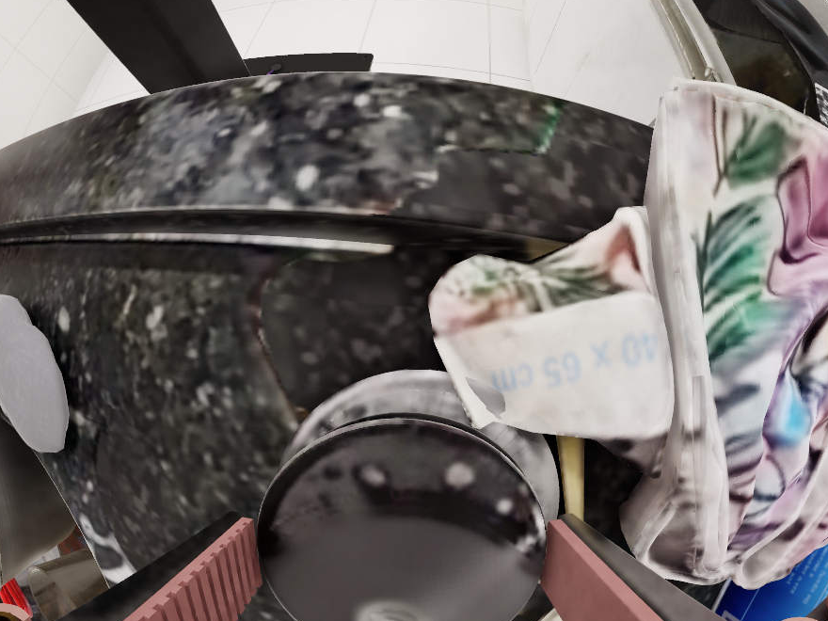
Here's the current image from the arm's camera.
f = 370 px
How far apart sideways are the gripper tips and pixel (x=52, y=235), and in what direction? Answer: 16.3 centimetres left.
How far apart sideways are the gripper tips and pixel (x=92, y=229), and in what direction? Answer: 12.1 centimetres left.
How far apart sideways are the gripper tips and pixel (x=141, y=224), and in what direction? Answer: 8.8 centimetres left.
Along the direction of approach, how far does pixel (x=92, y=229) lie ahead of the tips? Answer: Approximately 1.0 centimetres.
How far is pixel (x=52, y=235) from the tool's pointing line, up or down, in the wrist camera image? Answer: 10.0 centimetres up.
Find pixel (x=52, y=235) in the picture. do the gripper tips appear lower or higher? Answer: Lower.
